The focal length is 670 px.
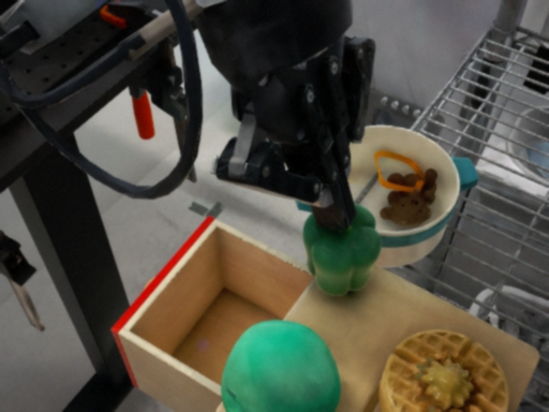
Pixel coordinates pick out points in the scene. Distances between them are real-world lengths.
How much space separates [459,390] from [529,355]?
0.071 m

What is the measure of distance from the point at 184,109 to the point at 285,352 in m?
0.451

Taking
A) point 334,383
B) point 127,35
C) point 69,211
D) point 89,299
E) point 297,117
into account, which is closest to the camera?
point 297,117

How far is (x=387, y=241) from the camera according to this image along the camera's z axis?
1.800ft

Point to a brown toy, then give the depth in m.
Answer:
(412, 188), 0.615 m

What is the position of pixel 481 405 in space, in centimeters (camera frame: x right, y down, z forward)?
(11.7, 11.2, 37.8)

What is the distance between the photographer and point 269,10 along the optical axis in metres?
0.286

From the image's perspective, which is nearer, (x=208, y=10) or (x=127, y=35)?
(x=208, y=10)

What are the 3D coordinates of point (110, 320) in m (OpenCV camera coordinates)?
(-0.258, 0.180, 1.058)

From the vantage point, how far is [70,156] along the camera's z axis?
0.928 ft

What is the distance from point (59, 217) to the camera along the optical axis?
0.830m

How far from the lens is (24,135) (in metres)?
0.642

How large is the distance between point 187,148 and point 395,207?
0.414 m

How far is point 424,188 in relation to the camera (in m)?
0.617

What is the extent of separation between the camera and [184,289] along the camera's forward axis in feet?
1.625

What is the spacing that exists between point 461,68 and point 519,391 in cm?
44.3

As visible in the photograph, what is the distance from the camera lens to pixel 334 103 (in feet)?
1.154

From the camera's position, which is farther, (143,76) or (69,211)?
(69,211)

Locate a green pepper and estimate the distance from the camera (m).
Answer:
[336, 251], 0.403 m
